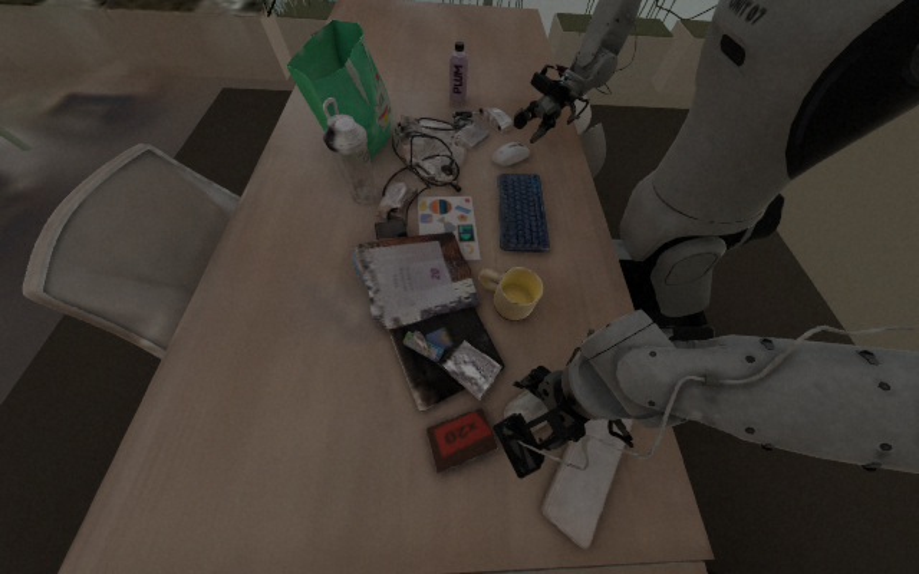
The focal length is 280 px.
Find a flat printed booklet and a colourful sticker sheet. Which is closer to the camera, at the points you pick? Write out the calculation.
Flat printed booklet: at (386, 269), depth ≈ 64.2 cm
Colourful sticker sheet: at (453, 215), depth ≈ 77.8 cm
Compare the depths: 64.2 < 77.8
Closer to the camera: flat printed booklet
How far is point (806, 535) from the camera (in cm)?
108.7
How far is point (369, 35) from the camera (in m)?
1.253
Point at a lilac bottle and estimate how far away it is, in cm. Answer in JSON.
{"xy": [458, 72], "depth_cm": 93.5}
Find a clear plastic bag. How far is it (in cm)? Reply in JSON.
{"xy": [408, 128], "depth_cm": 89.9}
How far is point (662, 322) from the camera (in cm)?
122.0
